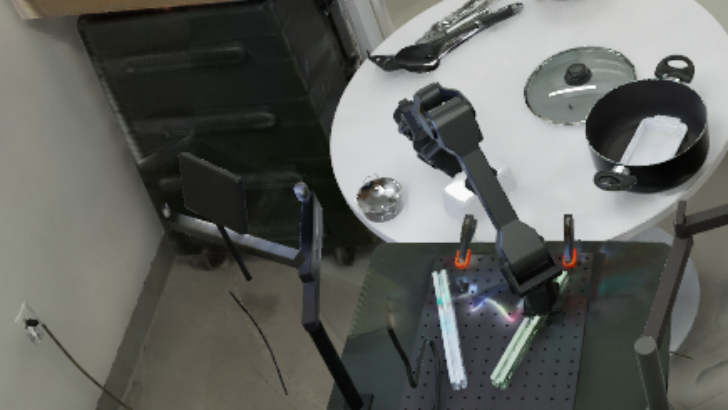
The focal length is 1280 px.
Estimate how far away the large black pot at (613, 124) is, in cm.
256.0
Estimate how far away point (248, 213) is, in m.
3.509
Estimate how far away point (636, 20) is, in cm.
290.1
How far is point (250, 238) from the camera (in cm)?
210.7
